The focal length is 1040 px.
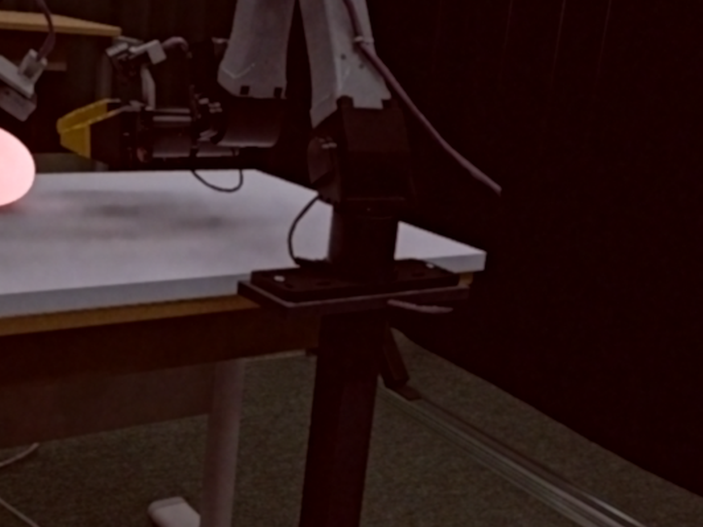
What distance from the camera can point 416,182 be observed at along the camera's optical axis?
9.239 feet

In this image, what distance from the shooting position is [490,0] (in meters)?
2.517

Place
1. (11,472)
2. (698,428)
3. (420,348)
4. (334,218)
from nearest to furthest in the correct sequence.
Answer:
(334,218) < (11,472) < (698,428) < (420,348)

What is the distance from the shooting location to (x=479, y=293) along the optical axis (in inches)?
102.15

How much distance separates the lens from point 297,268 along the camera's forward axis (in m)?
0.944

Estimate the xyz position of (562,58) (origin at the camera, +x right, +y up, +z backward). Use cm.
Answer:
(46.1, 44.8, -231.3)

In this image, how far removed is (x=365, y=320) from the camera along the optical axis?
0.944 metres

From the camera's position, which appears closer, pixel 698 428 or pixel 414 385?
pixel 698 428

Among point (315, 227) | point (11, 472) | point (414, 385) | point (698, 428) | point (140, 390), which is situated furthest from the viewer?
point (414, 385)

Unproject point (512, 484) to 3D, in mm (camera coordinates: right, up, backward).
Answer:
(314, -433, -2052)

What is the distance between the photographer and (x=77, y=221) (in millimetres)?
1131

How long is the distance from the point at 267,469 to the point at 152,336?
0.952 metres

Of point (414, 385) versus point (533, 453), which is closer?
point (533, 453)

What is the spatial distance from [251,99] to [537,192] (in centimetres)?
140.7

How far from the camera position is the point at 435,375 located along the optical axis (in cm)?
260.5

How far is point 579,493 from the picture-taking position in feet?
6.383

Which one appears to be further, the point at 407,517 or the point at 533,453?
the point at 533,453

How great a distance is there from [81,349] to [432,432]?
1.307m

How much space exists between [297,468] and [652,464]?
0.739 meters

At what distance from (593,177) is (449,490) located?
74.9cm

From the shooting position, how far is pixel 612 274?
2.225 m

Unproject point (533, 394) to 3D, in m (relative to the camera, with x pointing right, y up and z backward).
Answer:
(0.425, -0.307, -2.459)

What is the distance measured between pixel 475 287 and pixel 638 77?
2.248 ft
